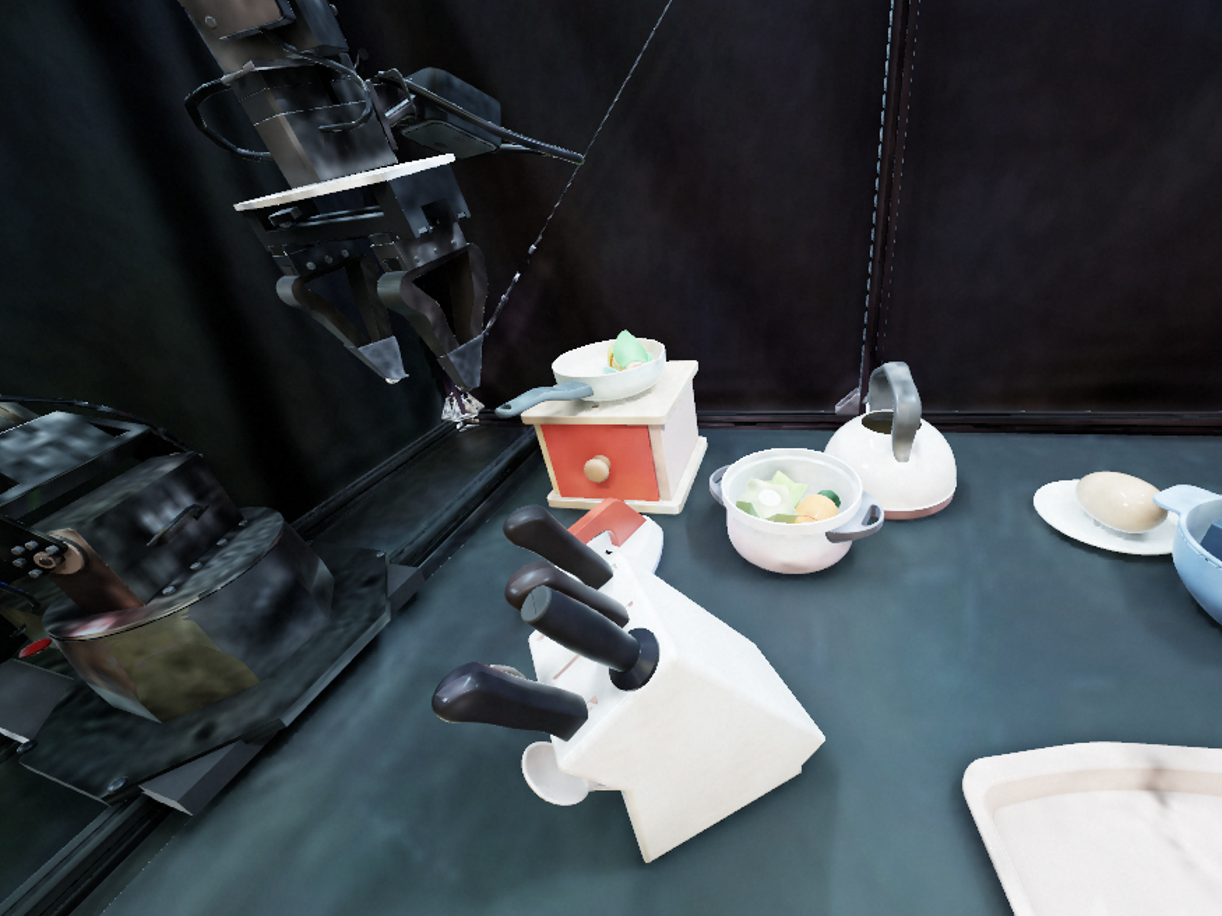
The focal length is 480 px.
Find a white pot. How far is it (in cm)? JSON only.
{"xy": [826, 542], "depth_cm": 37.0}
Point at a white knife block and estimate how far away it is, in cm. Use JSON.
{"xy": [665, 753], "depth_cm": 20.0}
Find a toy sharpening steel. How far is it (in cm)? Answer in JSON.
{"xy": [588, 631], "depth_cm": 16.1}
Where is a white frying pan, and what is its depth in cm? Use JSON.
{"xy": [585, 362], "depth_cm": 53.0}
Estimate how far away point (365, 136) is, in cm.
24.3
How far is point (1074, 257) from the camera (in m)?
0.464
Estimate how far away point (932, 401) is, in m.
0.572
